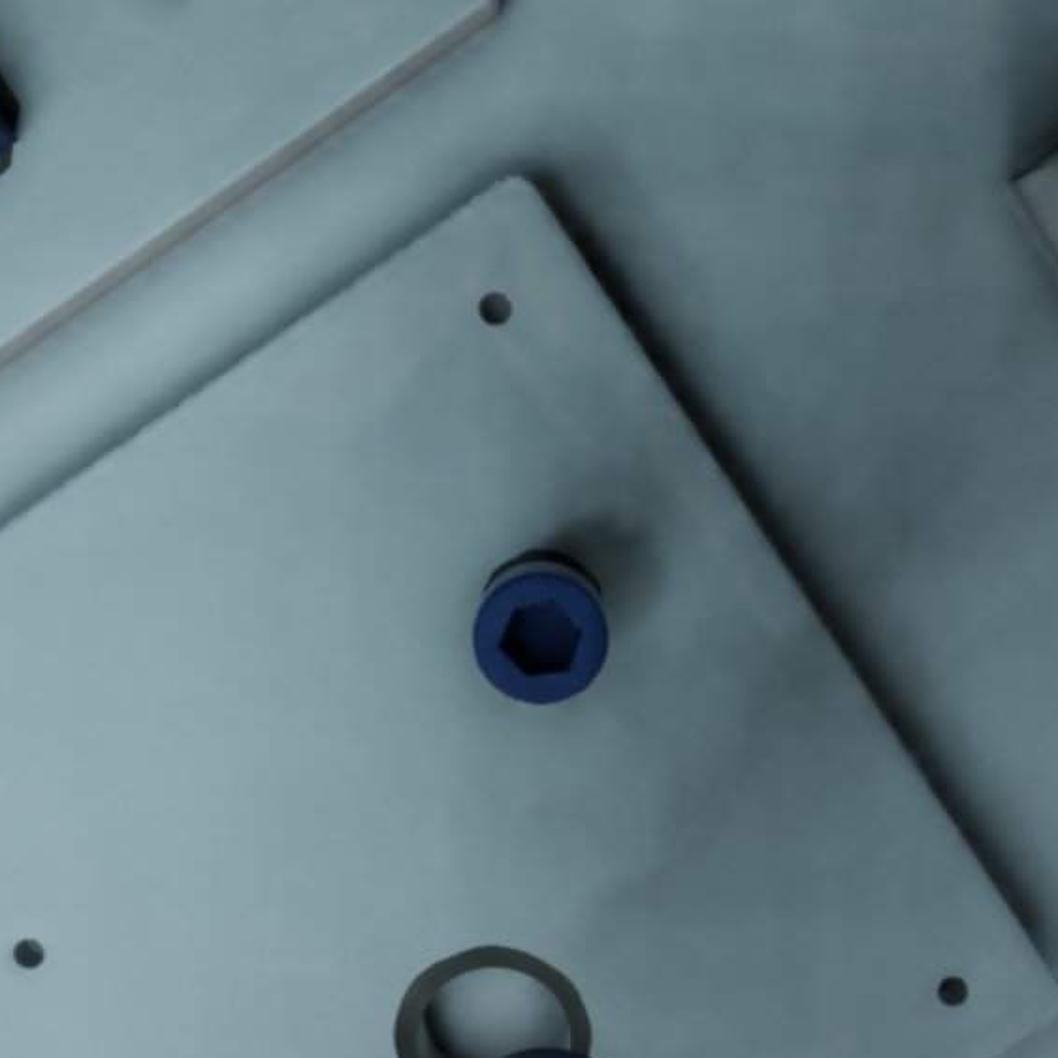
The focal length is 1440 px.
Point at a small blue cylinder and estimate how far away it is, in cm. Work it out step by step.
Position in the image: (552, 659)
Endpoints: (541, 561), (541, 703)
Apparent size = 703 - 561 = 142 px
Real size ≈ 1.4 cm
Depth = focal length · real size / apparent size = 1440 · 1.4 / 142 = 14.2 cm
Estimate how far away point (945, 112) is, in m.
0.156
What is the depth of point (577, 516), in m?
0.153
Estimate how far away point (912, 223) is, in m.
0.157
